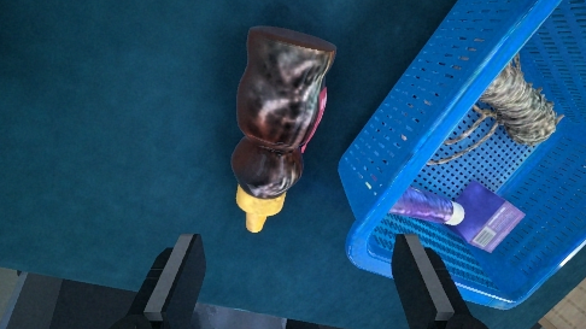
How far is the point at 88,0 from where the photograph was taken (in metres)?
0.19

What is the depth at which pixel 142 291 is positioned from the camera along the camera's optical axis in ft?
0.35

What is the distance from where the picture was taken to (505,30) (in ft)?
0.59

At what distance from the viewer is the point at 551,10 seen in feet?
0.59

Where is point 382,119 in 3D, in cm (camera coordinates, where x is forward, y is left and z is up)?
(27.2, -7.6, 3.8)

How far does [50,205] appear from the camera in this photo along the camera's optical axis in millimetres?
240

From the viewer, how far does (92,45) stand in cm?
20.1

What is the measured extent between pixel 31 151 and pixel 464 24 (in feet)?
1.04

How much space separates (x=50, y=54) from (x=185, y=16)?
3.26 inches

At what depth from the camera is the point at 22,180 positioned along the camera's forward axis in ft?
0.74

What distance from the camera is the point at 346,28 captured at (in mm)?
254

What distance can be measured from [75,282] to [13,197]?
0.612ft

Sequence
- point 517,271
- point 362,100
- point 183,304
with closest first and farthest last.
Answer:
point 183,304, point 362,100, point 517,271

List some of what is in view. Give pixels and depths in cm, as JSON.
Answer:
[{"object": "beige rope", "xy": [513, 104], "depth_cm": 31.3}, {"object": "purple box", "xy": [481, 210], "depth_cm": 38.8}, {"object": "brown sauce bottle", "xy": [275, 103], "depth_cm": 20.0}]

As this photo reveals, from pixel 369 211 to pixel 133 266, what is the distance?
0.22 m

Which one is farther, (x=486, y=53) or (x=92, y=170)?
(x=92, y=170)

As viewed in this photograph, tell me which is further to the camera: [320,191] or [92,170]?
[320,191]

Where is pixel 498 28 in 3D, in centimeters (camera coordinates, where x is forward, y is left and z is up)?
(20.9, -13.5, 8.9)
